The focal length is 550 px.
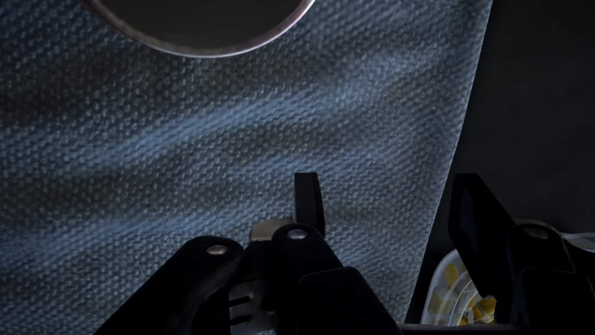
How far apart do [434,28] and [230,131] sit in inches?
4.89

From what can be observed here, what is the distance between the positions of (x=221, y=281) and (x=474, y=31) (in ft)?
0.788

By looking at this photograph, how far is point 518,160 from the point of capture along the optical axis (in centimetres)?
35.7

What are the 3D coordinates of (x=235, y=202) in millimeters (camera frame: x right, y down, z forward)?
(-35, 20, 308)

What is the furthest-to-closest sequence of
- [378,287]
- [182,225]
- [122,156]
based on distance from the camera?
[378,287] > [182,225] > [122,156]

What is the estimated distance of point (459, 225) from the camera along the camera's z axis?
16.4 centimetres

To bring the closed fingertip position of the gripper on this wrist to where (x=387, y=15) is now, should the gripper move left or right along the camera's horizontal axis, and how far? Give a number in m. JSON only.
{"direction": "right", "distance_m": 0.021}

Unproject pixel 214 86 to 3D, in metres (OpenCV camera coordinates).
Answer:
(-0.042, -0.041, 0.275)

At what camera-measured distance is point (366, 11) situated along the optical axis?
0.285 meters

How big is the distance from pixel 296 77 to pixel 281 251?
180 millimetres

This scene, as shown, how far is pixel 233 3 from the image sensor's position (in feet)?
0.779

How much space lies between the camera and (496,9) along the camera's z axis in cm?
31.0

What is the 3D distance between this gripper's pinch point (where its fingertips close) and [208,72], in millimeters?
135

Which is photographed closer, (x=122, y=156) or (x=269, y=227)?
(x=269, y=227)

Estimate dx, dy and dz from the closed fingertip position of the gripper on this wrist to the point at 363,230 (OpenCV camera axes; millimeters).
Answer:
(14, 29, 161)

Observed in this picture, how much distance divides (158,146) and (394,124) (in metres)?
0.133

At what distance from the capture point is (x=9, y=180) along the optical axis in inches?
10.81

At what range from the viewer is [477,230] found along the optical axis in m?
0.147

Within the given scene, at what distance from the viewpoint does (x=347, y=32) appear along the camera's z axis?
0.286m

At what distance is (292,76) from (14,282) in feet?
0.615

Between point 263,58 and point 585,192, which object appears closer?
point 263,58

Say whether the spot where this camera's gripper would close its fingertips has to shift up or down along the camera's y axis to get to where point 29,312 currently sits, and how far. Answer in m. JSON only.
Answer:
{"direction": "down", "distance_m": 0.071}

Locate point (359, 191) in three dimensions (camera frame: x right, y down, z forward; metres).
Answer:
(0.037, 0.015, 0.329)

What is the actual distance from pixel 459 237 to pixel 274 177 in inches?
6.26

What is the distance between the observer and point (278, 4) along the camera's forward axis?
209 millimetres

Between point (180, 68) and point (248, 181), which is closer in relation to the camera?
point (180, 68)

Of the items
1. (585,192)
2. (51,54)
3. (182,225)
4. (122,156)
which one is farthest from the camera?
(585,192)
